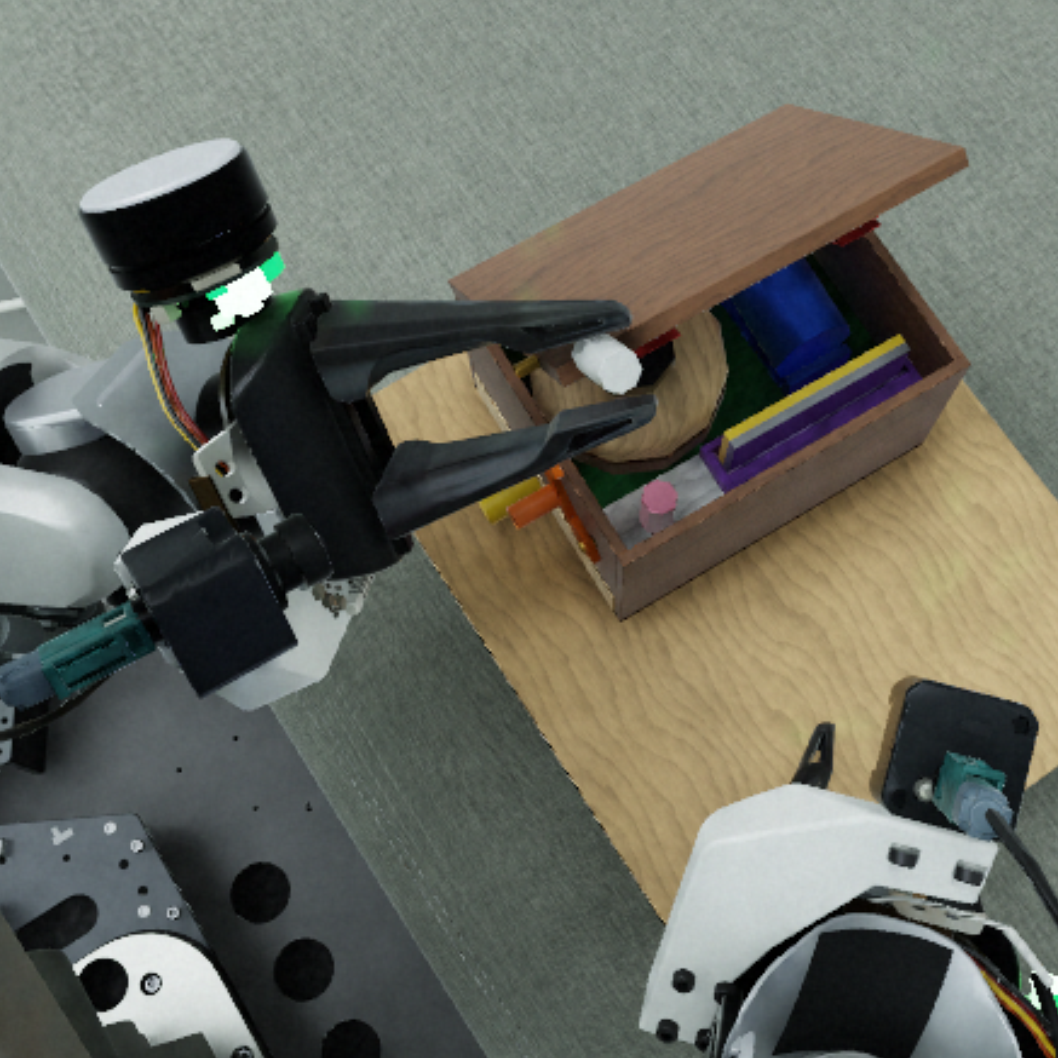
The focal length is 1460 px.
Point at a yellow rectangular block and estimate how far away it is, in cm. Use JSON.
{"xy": [887, 364], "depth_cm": 48.6}
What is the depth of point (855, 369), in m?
0.483
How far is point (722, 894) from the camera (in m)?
0.332
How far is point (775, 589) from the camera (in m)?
0.525
